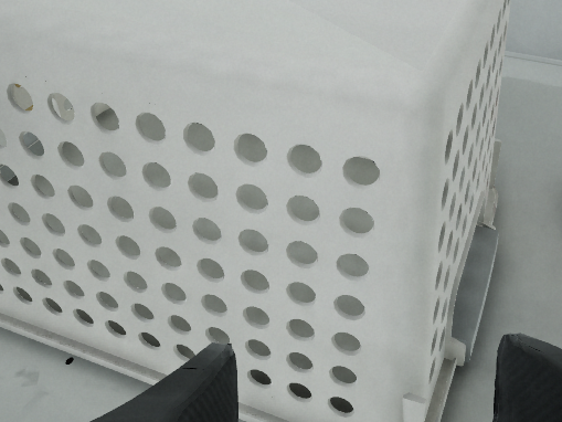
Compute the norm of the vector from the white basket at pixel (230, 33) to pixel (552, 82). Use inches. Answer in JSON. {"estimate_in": 13.4}
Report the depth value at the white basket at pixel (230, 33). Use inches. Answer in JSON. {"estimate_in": 6.1}
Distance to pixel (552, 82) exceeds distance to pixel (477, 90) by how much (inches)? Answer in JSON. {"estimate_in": 9.0}
